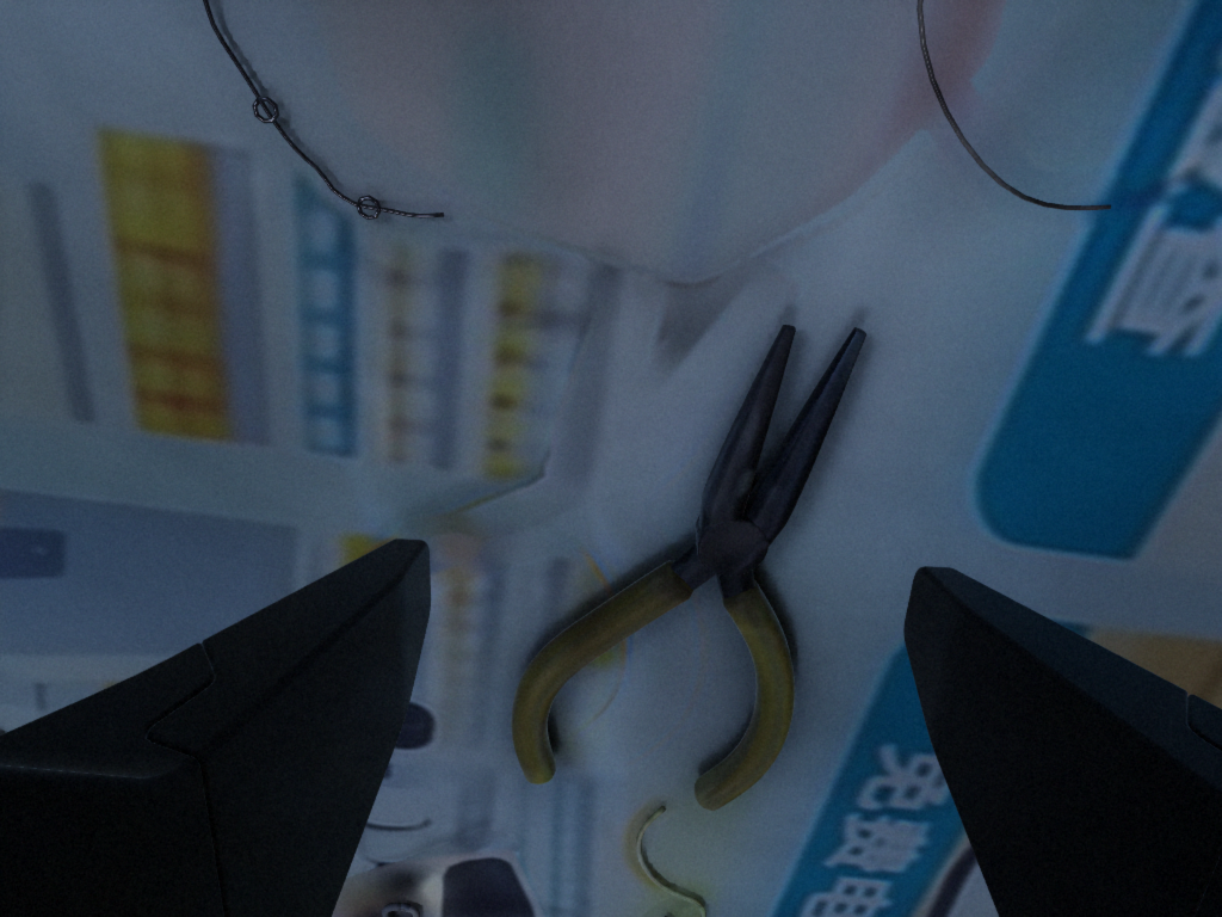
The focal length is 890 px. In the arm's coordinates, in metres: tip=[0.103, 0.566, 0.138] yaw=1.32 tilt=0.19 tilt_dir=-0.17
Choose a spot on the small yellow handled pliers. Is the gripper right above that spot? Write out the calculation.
Small yellow handled pliers: pixel (733, 525)
Going straight down, the gripper lands at: (654, 369)
Offset right in the image ≈ 0.017 m
Offset up in the image ≈ -0.029 m
Image right, in the arm's axes = (cos(yaw), sin(yaw)) = (cos(1.32), sin(1.32)) = (0.248, 0.969)
Image up, in the arm's axes = (-sin(yaw), cos(yaw)) = (-0.969, 0.248)
Move = offset right × image right + offset up × image up = 0.017 × (0.248, 0.969) + (-0.029) × (-0.969, 0.248) = (0.032, 0.009) m
New position = tip + move = (0.103, 0.566) + (0.032, 0.009) = (0.135, 0.575) m
Length of the move = √(0.032² + 0.009²) = 0.033 m
Lined up (within 0.02 m)? 0.033 ≥ 0.02, so no
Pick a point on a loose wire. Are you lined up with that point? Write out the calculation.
Loose wire: pixel (1028, 199)
Going straight down, the gripper lands at: (654, 369)
Offset right in the image ≈ 0.058 m
Offset up in the image ≈ 0.034 m
Image right, in the arm's axes = (cos(yaw), sin(yaw)) = (cos(1.32), sin(1.32)) = (0.248, 0.969)
Image up, in the arm's axes = (-sin(yaw), cos(yaw)) = (-0.969, 0.248)
Move = offset right × image right + offset up × image up = 0.058 × (0.248, 0.969) + 0.034 × (-0.969, 0.248) = (-0.019, 0.065) m
New position = tip + move = (0.103, 0.566) + (-0.019, 0.065) = (0.084, 0.631) m
Length of the move = √((-0.019)² + 0.065²) = 0.068 m
Lined up (within 0.02 m)? 0.068 ≥ 0.02, so no
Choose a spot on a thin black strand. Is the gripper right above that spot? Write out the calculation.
Thin black strand: pixel (209, 13)
Going straight down, the gripper lands at: (654, 369)
Offset right in the image ≈ -0.069 m
Offset up in the image ≈ 0.056 m
Image right, in the arm's axes = (cos(yaw), sin(yaw)) = (cos(1.32), sin(1.32)) = (0.248, 0.969)
Image up, in the arm's axes = (-sin(yaw), cos(yaw)) = (-0.969, 0.248)
Move = offset right × image right + offset up × image up = -0.069 × (0.248, 0.969) + 0.056 × (-0.969, 0.248) = (-0.071, -0.053) m
New position = tip + move = (0.103, 0.566) + (-0.071, -0.053) = (0.032, 0.513) m
Length of the move = √((-0.071)² + (-0.053)²) = 0.089 m
Lined up (within 0.02 m)? 0.089 ≥ 0.02, so no
